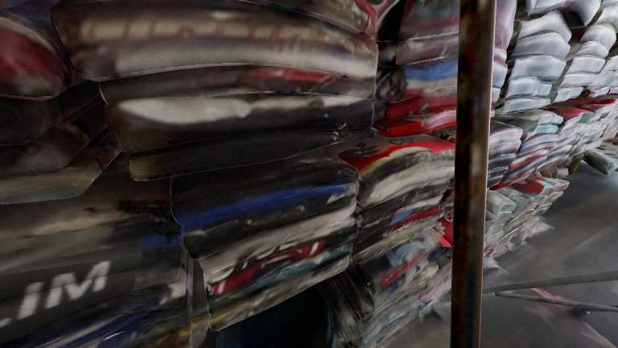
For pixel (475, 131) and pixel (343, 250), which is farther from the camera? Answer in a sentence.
Checking pixel (475, 131) against pixel (343, 250), the farther from the camera turns out to be pixel (343, 250).

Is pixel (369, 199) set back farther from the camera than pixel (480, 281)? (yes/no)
yes

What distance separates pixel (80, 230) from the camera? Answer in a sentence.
Measured from the camera, pixel (80, 230) is 0.233 metres away.

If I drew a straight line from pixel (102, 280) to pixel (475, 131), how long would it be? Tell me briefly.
Straight-line distance, pixel (102, 280) to pixel (475, 131): 0.382 metres.

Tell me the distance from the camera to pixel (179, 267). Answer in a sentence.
From the viewpoint of this photo, pixel (179, 267) is 0.252 metres away.

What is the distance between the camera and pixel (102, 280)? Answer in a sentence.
From where the picture was taken, pixel (102, 280) is about 0.213 metres away.

